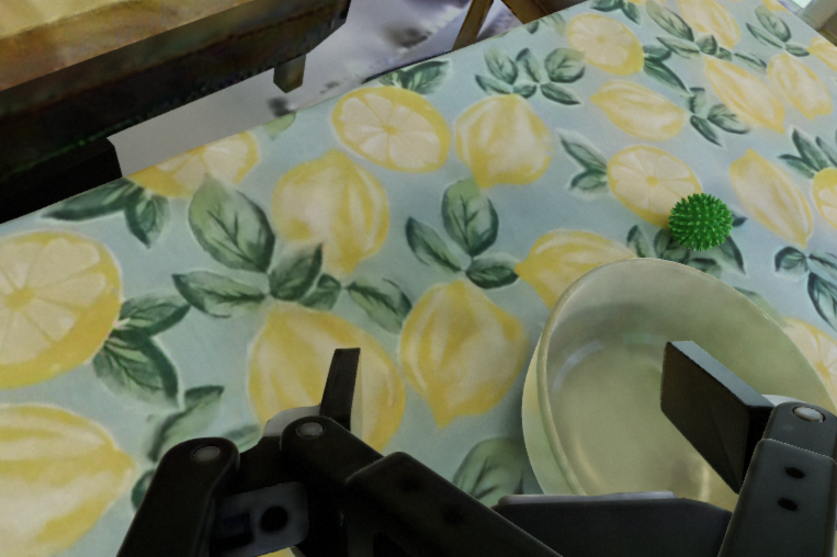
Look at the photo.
* **jaw tip to the green spiky ball at 690,217 distance:** 0.242 metres
* **gripper move toward the point at 612,122:** Right 0.136 metres, up 0.061 metres and forward 0.277 metres
